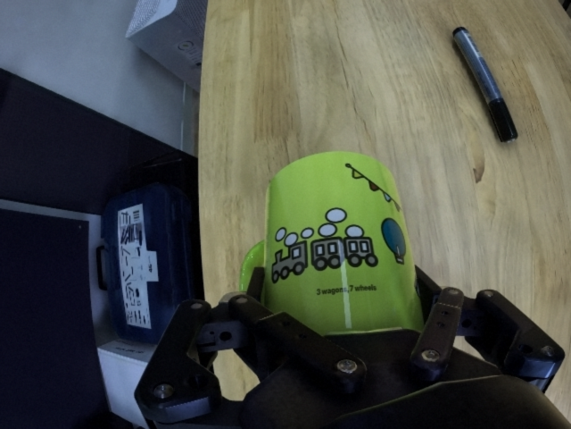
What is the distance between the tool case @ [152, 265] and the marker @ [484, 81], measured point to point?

660 mm

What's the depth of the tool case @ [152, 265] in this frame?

576 mm

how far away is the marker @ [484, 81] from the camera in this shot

194 mm

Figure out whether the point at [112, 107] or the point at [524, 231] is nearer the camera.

The point at [524, 231]

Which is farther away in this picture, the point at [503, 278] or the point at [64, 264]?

The point at [64, 264]

